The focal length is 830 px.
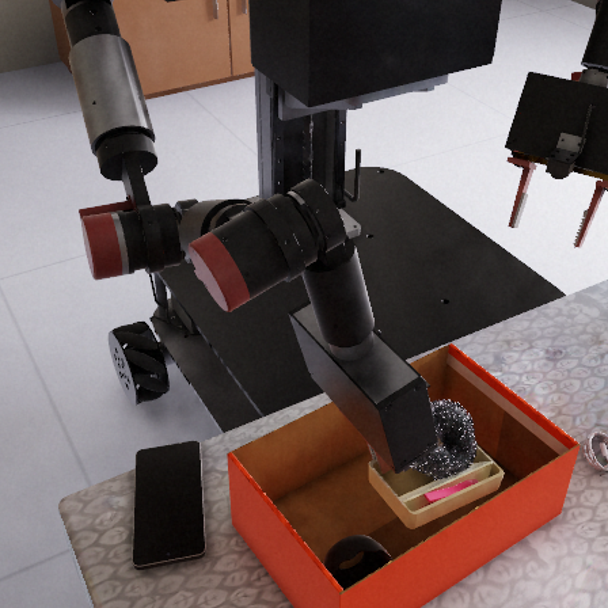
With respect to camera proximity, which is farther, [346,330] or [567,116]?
[567,116]

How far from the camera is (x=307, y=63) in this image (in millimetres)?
988

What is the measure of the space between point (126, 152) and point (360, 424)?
1.165 ft

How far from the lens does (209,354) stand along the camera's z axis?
148.5 centimetres

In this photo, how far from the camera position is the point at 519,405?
86.0cm

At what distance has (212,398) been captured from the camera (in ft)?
4.59

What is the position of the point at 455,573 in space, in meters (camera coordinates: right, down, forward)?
(0.144, 0.256, 0.793)

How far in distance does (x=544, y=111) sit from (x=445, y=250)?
1.793 feet

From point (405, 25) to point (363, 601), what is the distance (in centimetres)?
68.2

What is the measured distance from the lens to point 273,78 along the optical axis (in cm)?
108.1

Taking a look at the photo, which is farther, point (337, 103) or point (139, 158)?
point (337, 103)

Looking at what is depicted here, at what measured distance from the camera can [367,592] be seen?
70.5 centimetres

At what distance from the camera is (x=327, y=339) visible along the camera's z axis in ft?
2.12

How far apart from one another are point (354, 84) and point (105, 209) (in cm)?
38.8

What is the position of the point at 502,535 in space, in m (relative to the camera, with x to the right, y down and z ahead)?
(0.194, 0.226, 0.813)

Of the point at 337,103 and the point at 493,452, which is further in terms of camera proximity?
the point at 337,103

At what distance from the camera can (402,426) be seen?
2.116 feet

